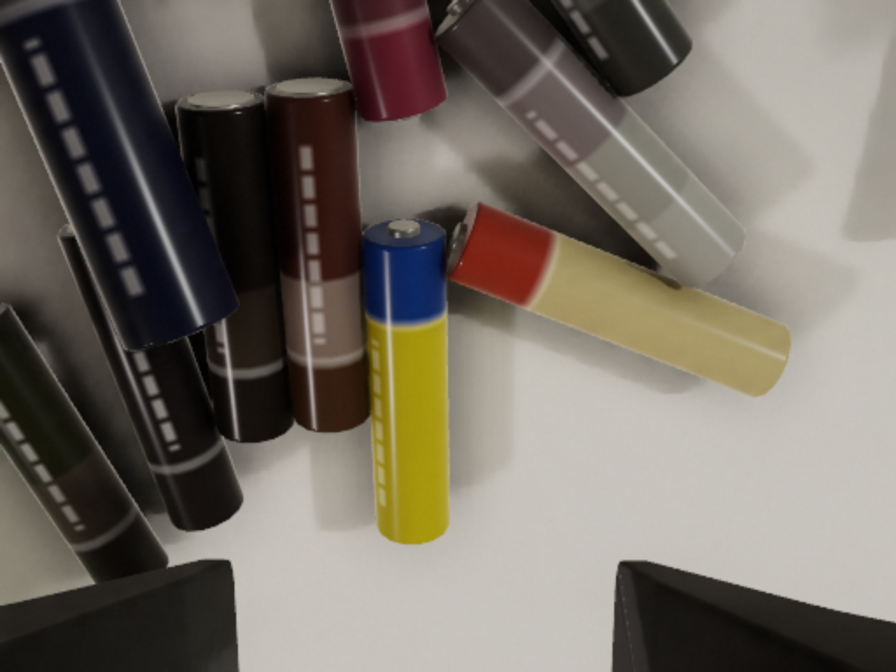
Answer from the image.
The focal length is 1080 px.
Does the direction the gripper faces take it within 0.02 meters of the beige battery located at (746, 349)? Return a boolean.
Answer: false
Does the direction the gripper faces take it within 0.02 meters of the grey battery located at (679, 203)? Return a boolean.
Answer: false
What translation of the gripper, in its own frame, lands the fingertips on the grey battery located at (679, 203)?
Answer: right 0.029 meters, up 0.032 meters, forward 0.040 meters
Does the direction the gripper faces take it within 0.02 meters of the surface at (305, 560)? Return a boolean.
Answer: false
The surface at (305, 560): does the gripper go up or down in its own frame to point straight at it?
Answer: down
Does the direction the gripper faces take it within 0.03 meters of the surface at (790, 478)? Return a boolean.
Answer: false
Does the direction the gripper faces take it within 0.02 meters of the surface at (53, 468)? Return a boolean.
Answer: false
